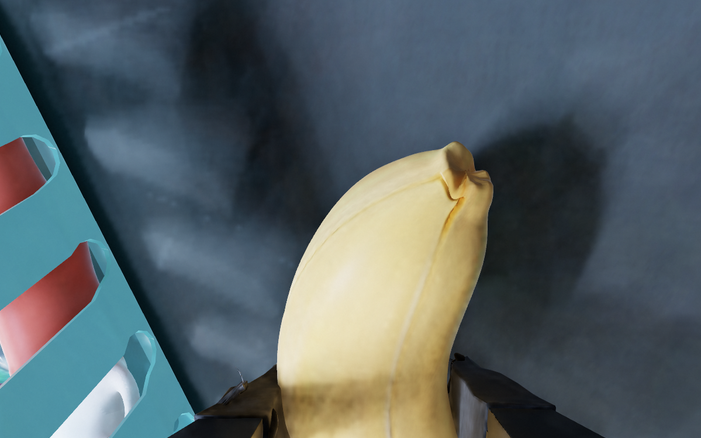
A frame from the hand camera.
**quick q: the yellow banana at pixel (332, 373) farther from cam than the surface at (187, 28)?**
no

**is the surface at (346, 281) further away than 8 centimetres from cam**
yes

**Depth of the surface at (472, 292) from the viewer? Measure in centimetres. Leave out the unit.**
12

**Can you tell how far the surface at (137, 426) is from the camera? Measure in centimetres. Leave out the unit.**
19

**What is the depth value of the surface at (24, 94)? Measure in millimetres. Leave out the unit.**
184

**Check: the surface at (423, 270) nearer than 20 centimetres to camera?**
yes

